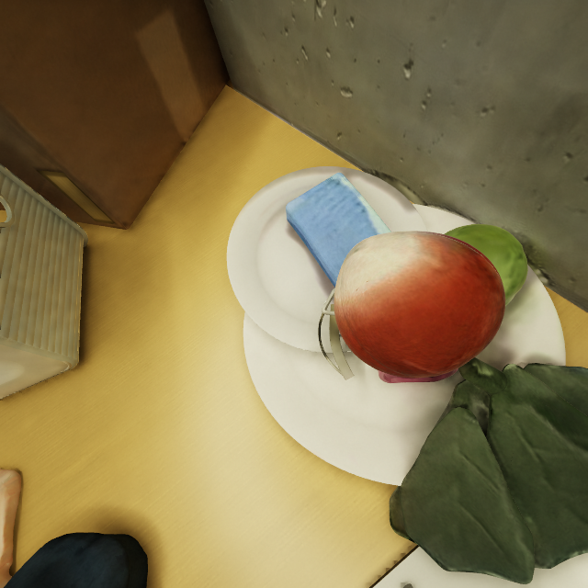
Pixel <30, 287> nearer to the lens than pixel <525, 54>? True or false? False
From the camera, how far is pixel <381, 493>? Reply in plain English. Seen from the camera, pixel <381, 493> lies at a depth of 18.7 cm.
please estimate depth for pixel <358, 355>
Reply in plain English. The scene depth at pixel <358, 355> is 15.3 cm.
Distance from camera to pixel <277, 220>: does it exceed 10 cm? True or false? True
Kindly provide the distance between pixel <525, 54> and pixel <277, 220>. Reply in plain English. Measured in 3D, the distance from pixel <525, 54> to pixel <277, 220> is 19.3 cm.
Please determine how far apart pixel <381, 493> and pixel <45, 586> are. Reply in plain English. The Euclidean distance from pixel <381, 493> to pixel <45, 586> measures 19.2 cm.
Which is nearer to the camera, would you say: pixel <41, 438> or pixel <45, 586>? Reply in plain English. Checking pixel <41, 438> against pixel <45, 586>, the one with less depth is pixel <45, 586>.
